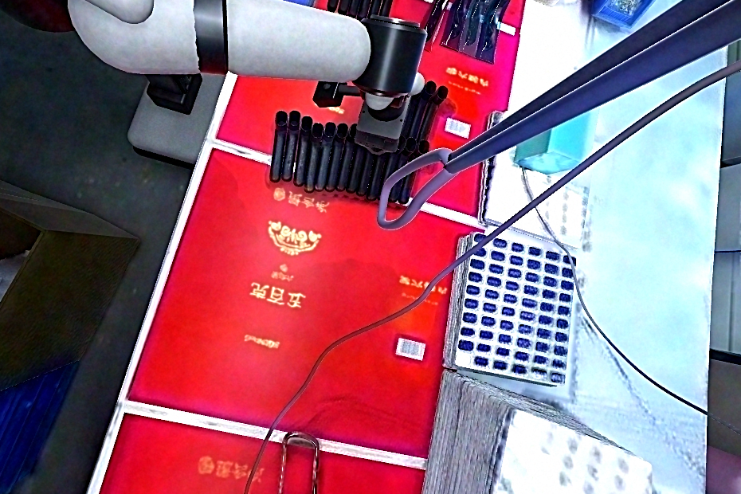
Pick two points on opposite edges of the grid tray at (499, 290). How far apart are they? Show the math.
Real size ~ 26.6 cm
Edges: (507, 376), (526, 244)
Apparent size = sqrt((526 - 507)**2 + (376 - 244)**2) = 133 px
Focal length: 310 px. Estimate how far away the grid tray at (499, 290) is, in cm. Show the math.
Depth = focal length * real size / apparent size = 310 * 26.6 / 133 = 62.0 cm
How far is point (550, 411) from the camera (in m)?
0.60
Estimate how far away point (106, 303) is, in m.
1.20
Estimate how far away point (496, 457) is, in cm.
47.1
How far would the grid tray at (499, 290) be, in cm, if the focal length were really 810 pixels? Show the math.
Depth = focal length * real size / apparent size = 810 * 26.6 / 133 = 162.0 cm
